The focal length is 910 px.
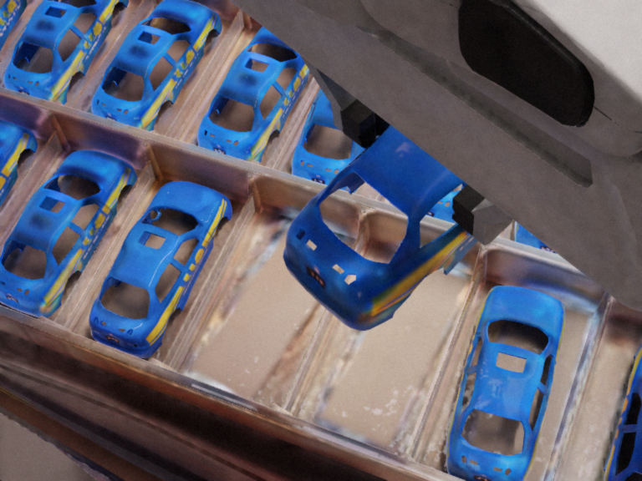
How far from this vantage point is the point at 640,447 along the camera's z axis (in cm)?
49.2

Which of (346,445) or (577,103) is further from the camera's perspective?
(346,445)

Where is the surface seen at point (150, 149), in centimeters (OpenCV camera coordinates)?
(-11.8, -6.3, 63.2)

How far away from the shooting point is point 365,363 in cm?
57.3

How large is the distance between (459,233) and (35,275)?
0.397 meters

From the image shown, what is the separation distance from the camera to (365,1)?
189 millimetres

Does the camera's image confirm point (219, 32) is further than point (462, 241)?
Yes

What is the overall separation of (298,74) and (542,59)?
0.505m

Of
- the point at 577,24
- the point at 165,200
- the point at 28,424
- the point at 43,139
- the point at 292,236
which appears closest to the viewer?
the point at 577,24

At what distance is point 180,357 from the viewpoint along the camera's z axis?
585 millimetres

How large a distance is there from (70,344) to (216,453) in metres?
0.115

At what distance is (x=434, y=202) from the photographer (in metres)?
0.307

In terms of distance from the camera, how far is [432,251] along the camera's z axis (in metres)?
0.314

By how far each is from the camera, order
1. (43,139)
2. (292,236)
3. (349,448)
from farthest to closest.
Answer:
(43,139) > (349,448) > (292,236)

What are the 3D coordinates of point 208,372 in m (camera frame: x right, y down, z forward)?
(-0.071, 0.084, 0.581)

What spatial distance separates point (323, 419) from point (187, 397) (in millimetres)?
84

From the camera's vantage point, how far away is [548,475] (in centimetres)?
52.5

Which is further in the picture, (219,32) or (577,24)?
(219,32)

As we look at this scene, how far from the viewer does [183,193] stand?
62.4 centimetres

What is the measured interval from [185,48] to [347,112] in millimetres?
425

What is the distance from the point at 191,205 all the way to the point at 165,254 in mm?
50

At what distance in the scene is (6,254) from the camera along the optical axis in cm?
62.0

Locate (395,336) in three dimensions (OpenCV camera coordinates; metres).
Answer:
(0.047, 0.061, 0.579)
